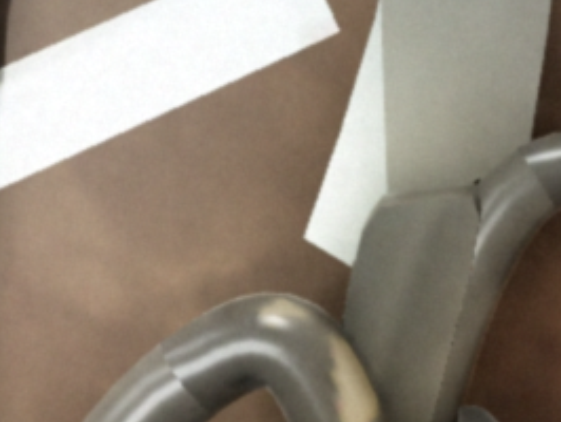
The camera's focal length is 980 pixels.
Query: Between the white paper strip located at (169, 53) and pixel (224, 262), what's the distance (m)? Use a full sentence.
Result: Going straight from the white paper strip located at (169, 53) to pixel (224, 262) covers 0.033 m.
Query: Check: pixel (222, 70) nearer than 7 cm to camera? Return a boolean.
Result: False
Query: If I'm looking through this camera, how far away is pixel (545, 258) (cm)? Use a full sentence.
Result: The range from the camera to pixel (545, 258) is 14.6 cm.
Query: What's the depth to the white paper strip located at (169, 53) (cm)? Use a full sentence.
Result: In this image, the depth of the white paper strip located at (169, 53) is roughly 15.1 cm.
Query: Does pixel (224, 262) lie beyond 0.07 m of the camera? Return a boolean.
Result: True
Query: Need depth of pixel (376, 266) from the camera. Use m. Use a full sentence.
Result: Seen from the camera, pixel (376, 266) lies at a depth of 0.108 m.
